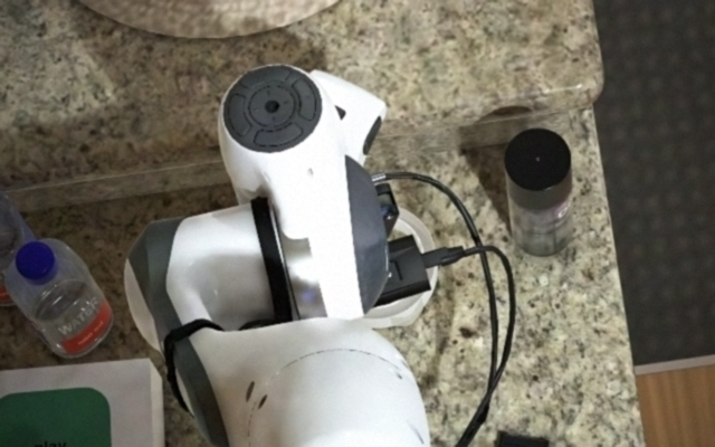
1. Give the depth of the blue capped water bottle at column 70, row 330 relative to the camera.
2.24 m.
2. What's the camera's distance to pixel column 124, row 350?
2.32 m.
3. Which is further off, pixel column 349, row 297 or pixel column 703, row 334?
Pixel column 703, row 334.
